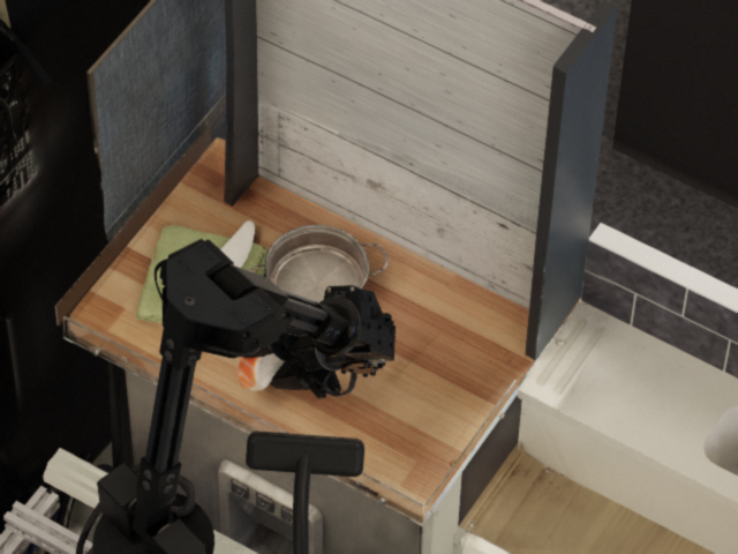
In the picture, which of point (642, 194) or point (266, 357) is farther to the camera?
point (642, 194)

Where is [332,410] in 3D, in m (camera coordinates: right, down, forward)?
(-0.033, 0.122, 2.734)

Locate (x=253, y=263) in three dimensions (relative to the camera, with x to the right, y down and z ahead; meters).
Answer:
(-0.110, -0.013, 2.823)

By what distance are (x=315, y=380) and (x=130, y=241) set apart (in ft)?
0.925

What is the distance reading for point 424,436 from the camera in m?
2.718

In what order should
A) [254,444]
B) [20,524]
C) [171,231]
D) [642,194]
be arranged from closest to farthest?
1. [254,444]
2. [20,524]
3. [171,231]
4. [642,194]

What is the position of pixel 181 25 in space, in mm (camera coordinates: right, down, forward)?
(-175, -235, 2784)

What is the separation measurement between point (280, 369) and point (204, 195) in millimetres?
250

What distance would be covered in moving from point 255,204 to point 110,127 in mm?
196

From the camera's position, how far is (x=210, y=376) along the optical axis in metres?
2.754

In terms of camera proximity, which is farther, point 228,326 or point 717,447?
point 717,447

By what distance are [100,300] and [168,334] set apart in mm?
473

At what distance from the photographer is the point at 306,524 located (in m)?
2.235

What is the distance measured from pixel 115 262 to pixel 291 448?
612 mm

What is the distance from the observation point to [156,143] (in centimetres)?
285.5

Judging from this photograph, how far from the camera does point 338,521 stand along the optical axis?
9.196ft

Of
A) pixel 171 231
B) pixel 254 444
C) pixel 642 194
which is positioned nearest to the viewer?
pixel 254 444

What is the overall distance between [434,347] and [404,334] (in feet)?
0.105

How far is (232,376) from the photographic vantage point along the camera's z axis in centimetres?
275.4

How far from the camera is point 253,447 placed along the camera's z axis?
7.429ft

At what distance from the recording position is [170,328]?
233.6 centimetres

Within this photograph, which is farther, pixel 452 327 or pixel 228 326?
pixel 452 327

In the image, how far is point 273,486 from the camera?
2820 millimetres
